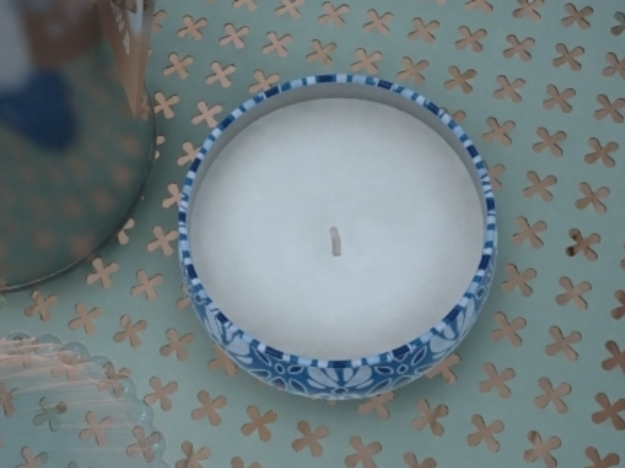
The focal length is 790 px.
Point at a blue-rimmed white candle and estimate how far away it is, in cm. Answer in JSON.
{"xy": [371, 220], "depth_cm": 15.2}
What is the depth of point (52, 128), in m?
0.142
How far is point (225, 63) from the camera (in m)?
0.199
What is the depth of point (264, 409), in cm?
17.1
